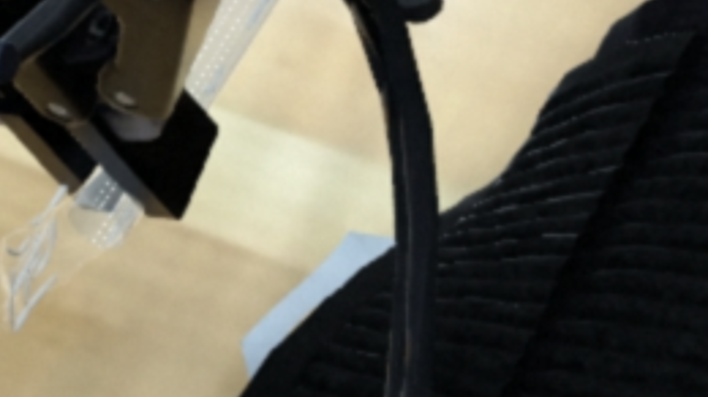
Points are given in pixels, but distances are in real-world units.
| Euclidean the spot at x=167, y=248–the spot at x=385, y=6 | 19.7cm |
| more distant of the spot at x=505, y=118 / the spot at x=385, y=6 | the spot at x=505, y=118 |
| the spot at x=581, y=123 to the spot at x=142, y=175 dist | 8.6cm |
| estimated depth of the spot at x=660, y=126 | 75.0cm |
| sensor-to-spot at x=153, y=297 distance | 81.4cm |
